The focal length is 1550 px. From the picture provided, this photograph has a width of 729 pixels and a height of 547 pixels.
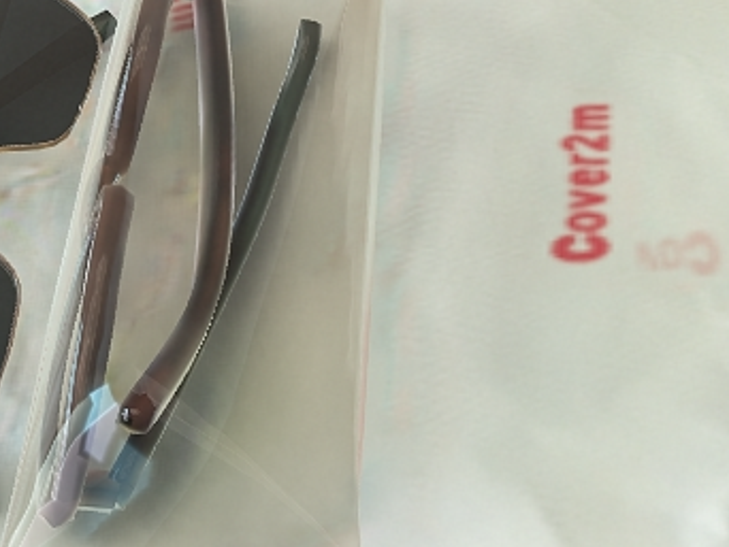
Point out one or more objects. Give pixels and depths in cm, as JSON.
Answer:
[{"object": "dark brown sunglasses", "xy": [209, 113], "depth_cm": 26.7}]

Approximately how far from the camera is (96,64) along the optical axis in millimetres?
324

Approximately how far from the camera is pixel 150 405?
223 mm

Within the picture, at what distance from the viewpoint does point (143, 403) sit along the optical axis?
223 millimetres

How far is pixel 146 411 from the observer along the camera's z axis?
0.727 ft

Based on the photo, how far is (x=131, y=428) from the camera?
0.223m

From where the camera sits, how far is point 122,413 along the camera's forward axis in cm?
22.2

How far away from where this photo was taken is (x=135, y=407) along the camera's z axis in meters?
0.222
